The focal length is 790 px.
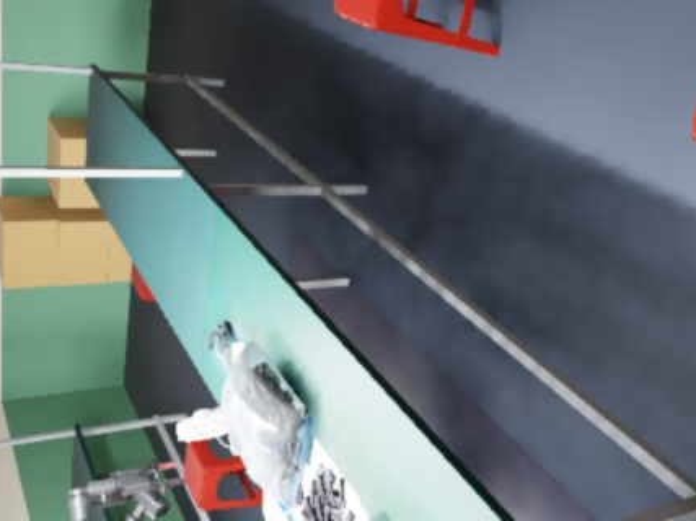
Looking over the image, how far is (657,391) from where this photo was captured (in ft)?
6.748

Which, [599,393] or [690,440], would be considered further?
[599,393]

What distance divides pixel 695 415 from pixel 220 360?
1.533m

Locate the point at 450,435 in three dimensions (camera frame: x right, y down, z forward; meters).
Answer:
(0.371, 0.634, 2.852)

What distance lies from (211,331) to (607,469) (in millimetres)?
1366

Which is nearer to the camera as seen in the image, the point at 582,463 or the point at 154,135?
the point at 582,463

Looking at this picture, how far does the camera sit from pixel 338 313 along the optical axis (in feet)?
11.596

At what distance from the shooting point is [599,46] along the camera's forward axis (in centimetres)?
216.6

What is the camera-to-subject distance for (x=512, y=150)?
2490 mm

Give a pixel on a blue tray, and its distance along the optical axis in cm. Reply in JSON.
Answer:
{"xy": [300, 477], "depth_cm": 221.9}

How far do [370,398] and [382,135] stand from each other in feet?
4.950

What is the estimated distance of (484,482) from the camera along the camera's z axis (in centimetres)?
269.6

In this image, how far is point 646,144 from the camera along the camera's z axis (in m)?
2.047

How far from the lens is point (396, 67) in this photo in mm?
3030

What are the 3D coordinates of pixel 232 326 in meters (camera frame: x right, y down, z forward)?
(-0.386, 0.221, 2.644)

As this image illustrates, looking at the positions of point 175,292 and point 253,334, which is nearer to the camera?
point 253,334

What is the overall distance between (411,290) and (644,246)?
110.7cm

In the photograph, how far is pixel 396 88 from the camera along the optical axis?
3037mm
